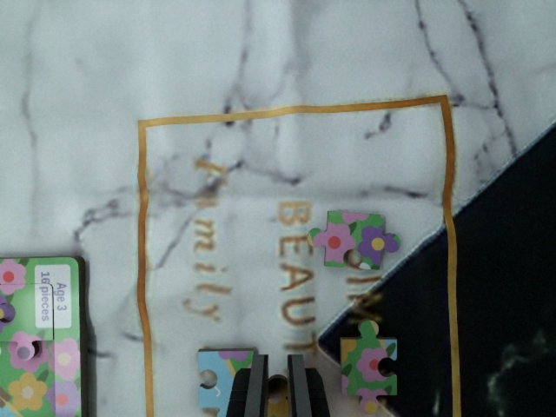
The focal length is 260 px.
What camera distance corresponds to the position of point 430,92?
0.14 meters

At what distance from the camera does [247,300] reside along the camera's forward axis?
14.3cm

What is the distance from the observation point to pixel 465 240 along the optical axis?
142mm

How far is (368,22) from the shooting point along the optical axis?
0.15 metres

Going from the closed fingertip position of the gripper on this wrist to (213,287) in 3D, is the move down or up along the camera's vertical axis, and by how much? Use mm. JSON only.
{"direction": "up", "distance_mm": 33}

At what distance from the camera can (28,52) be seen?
0.14 m

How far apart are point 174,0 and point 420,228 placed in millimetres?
187

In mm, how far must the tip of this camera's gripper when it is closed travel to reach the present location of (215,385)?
48

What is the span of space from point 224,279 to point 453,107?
0.514 feet

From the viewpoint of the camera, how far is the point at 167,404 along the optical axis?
0.14 m

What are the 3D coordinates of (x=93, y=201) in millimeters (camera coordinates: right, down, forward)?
(-103, -4, 145)

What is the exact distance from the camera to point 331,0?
146 mm

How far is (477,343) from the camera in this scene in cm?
14.4

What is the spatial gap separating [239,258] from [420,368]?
0.12 meters

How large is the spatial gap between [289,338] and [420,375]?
0.08 meters

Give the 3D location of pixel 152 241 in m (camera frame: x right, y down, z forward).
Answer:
(-0.068, 0.018, 0.141)

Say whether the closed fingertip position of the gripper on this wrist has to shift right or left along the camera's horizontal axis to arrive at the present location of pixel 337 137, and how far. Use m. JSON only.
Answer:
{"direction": "right", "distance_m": 0.033}

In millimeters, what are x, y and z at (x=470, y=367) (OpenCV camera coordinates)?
(106, 88, 144)

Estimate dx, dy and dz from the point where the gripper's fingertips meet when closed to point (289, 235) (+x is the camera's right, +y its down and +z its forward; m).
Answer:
(0.006, -0.061, 0.029)

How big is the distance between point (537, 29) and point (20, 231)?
0.30 meters

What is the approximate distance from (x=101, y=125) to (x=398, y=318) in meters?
0.20

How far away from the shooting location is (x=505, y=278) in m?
0.14
